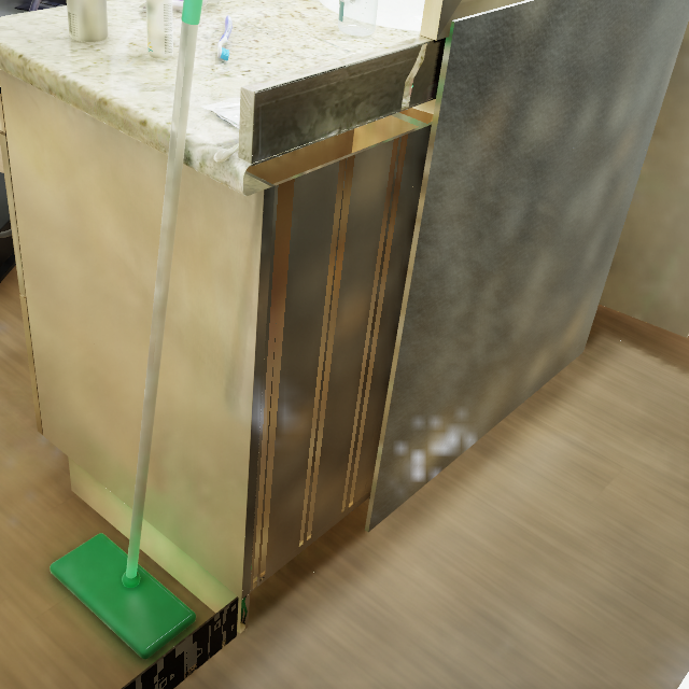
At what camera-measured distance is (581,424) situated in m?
1.985

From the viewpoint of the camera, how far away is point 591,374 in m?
2.145

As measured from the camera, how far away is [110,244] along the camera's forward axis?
1251 mm

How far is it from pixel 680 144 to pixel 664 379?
55.3 centimetres

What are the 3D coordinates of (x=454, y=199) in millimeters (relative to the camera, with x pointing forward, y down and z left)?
(1337, -216, -164)

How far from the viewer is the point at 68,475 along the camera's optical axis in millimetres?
1704

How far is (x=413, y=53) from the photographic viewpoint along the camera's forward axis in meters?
1.102

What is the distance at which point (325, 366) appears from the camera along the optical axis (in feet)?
4.238

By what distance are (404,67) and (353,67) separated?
10.2cm

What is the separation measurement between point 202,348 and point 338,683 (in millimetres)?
589

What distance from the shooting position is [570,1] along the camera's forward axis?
1337 mm

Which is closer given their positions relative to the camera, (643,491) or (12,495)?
(12,495)

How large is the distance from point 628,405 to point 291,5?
117.3cm

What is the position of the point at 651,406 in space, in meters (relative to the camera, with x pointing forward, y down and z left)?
(2.065, 0.142, -0.707)

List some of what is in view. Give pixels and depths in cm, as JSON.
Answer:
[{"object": "wooden furniture", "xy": [16, 243], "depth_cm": 143.0}]

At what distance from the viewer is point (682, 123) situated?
6.767 ft

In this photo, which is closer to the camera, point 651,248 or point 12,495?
point 12,495

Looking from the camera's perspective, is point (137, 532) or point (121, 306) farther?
point (137, 532)
